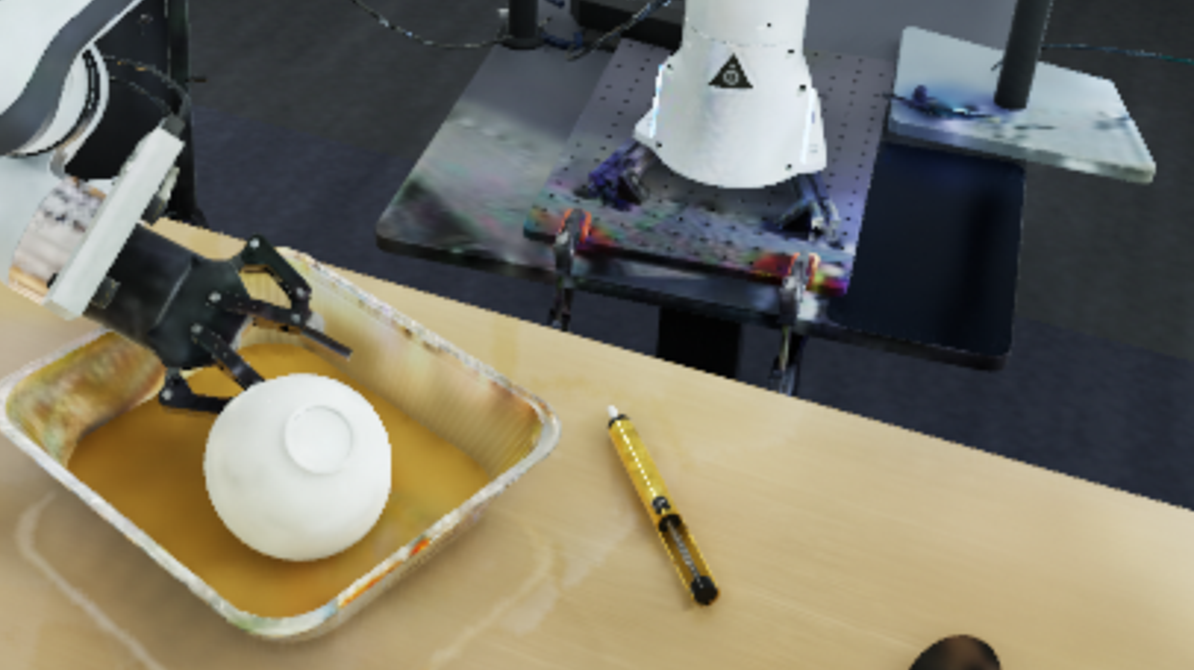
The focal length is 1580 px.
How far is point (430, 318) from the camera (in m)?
1.258
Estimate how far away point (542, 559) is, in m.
1.051
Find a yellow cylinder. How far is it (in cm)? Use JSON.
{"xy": [633, 454], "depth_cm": 111.0}
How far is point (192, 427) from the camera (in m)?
1.138
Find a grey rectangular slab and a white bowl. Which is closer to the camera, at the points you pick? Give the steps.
Grey rectangular slab: at (942, 83), depth ~ 169.7 cm
White bowl: at (274, 477), depth ~ 99.2 cm
Compare the depths: 99.2 < 169.7
Closer to the camera: white bowl
